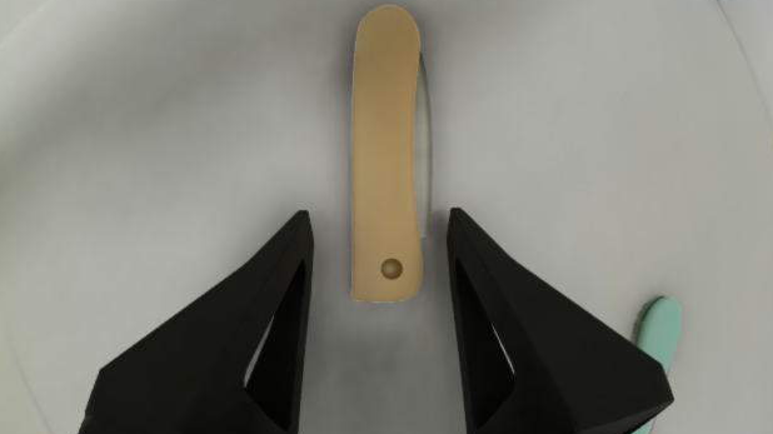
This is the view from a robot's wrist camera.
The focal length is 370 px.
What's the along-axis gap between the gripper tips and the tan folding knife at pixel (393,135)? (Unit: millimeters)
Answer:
19 millimeters.
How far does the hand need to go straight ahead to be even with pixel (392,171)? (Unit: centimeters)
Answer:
1.2 centimeters.
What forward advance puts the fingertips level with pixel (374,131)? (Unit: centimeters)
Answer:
2.0 centimeters.
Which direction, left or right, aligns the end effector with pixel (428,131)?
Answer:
Right.
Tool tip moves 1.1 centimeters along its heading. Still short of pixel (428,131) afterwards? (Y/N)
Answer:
Y.
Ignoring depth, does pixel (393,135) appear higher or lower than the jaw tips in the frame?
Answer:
Higher.
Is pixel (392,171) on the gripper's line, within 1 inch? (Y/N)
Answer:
Y.
